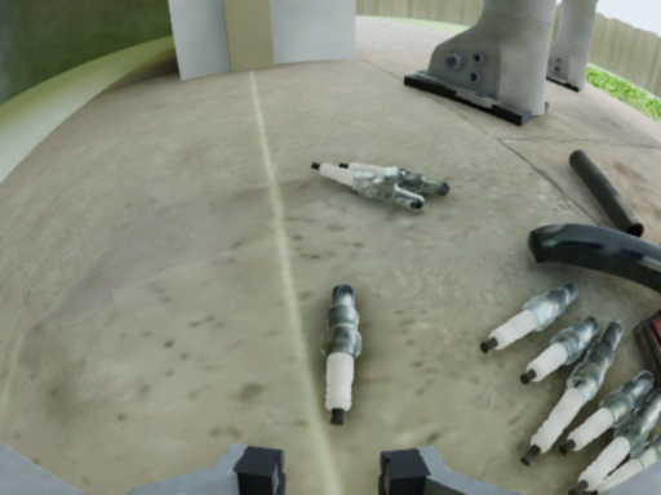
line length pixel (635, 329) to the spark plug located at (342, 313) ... 185 mm
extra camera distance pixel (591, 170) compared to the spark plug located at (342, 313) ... 95 mm
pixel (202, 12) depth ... 490 mm
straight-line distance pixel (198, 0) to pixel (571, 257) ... 732 mm
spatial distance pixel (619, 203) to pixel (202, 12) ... 745 mm
